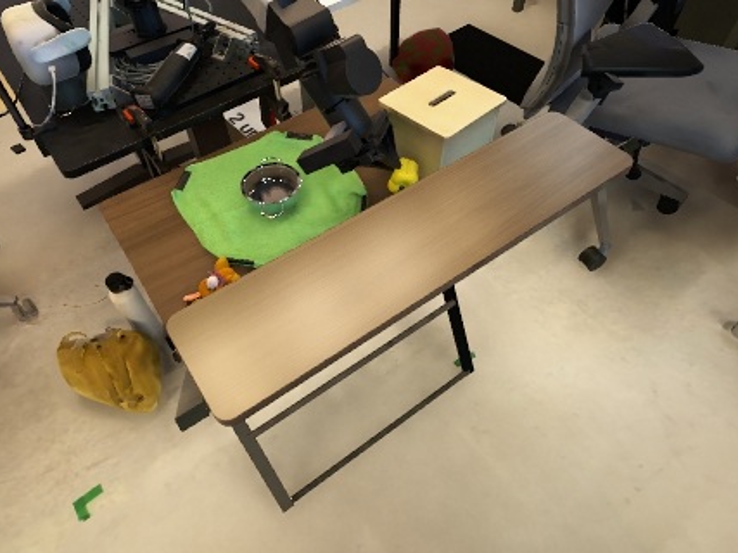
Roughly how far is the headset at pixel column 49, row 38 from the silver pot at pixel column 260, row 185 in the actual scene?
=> 43 centimetres
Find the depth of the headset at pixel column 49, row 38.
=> 82 centimetres
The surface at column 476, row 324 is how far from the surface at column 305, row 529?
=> 73 centimetres
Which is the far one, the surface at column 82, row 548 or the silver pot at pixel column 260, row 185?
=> the surface at column 82, row 548
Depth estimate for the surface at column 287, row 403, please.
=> 136 centimetres
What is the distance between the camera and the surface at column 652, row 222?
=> 174 centimetres
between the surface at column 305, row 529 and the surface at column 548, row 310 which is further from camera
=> the surface at column 548, row 310
